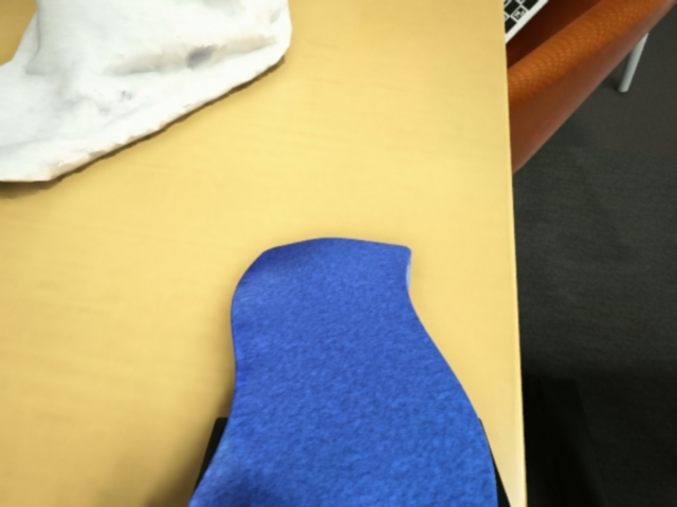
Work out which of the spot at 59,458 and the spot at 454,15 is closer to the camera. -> the spot at 59,458
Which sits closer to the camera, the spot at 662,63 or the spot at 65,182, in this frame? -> the spot at 65,182
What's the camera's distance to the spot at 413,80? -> 24.5 cm
